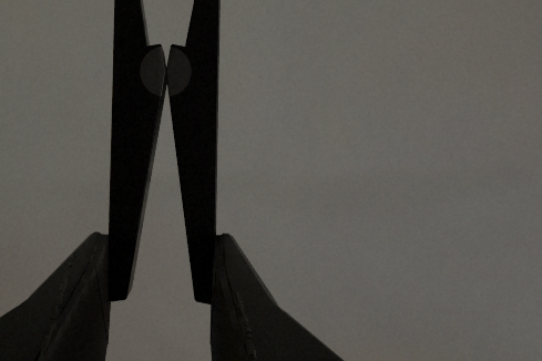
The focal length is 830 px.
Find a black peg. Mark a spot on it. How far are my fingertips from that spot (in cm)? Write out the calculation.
Where the fingertips would meet: pixel (159, 225), depth ~ 14.2 cm
Black peg: pixel (144, 114), depth ~ 14.5 cm
Forward = object depth - fingertip depth = 14.5 - 14.2 = 0.3 cm
Right of the fingertips ~ -0.3 cm
Down from the fingertips ~ -1.9 cm
Total distance = sqrt(forward**2 + right**2 + down**2) = sqrt(0.3**2 + (-0.3)**2 + (-1.9)**2) = 1.9 cm
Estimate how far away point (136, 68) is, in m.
0.145
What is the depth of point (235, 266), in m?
0.123
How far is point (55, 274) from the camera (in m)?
0.119
